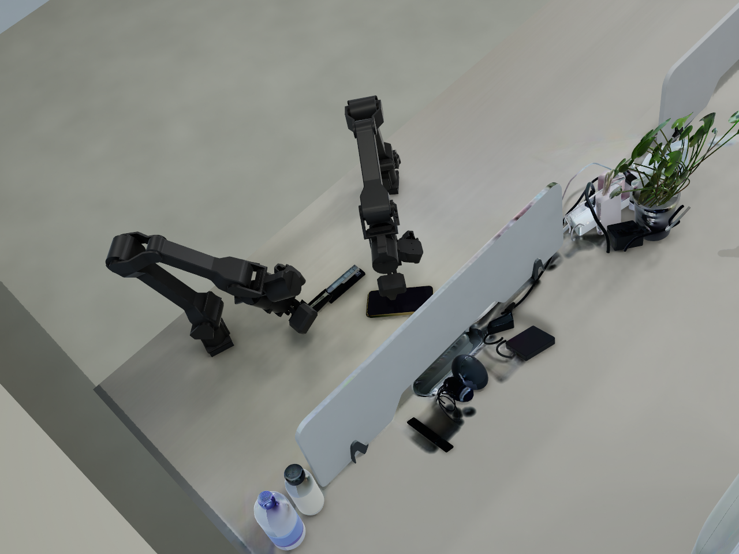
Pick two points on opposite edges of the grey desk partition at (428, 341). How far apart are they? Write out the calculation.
Real size ≈ 80.6 cm
Endpoints: (307, 463), (562, 208)
Size in the image = √((562 − 307)² + (463 − 208)²) = 361 px
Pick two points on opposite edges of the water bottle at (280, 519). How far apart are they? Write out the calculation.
Real size ≈ 7.2 cm
Endpoints: (264, 531), (295, 510)
Size in the image = √((295 − 264)² + (531 − 510)²) = 37 px
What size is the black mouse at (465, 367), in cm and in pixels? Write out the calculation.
Real size ≈ 9.5 cm
Endpoints: (453, 358), (486, 384)
Size in the image = √((486 − 453)² + (384 − 358)²) = 42 px
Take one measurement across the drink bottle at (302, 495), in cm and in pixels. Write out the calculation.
Real size ≈ 5.8 cm
Endpoints: (293, 501), (317, 486)
Size in the image = √((317 − 293)² + (501 − 486)²) = 28 px
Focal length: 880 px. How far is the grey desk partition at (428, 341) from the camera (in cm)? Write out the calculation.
Distance = focal length × real size ÷ size in the image = 880 × 80.6 ÷ 361 = 196.5 cm
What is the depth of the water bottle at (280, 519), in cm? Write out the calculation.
Distance = focal length × real size ÷ size in the image = 880 × 7.2 ÷ 37 = 171.2 cm
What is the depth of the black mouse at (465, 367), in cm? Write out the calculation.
Distance = focal length × real size ÷ size in the image = 880 × 9.5 ÷ 42 = 199.0 cm
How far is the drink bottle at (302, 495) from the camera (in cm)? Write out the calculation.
Distance = focal length × real size ÷ size in the image = 880 × 5.8 ÷ 28 = 182.3 cm
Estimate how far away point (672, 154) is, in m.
1.80
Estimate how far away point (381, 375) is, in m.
1.79
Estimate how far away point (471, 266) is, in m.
1.83
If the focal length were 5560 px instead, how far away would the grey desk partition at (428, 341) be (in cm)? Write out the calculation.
Distance = focal length × real size ÷ size in the image = 5560 × 80.6 ÷ 361 = 1241.4 cm
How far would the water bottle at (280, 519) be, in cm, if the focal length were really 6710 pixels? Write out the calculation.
Distance = focal length × real size ÷ size in the image = 6710 × 7.2 ÷ 37 = 1305.7 cm
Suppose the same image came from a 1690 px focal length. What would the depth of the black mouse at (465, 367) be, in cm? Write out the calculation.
Distance = focal length × real size ÷ size in the image = 1690 × 9.5 ÷ 42 = 382.3 cm
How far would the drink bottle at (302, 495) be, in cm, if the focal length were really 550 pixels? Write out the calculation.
Distance = focal length × real size ÷ size in the image = 550 × 5.8 ÷ 28 = 113.9 cm
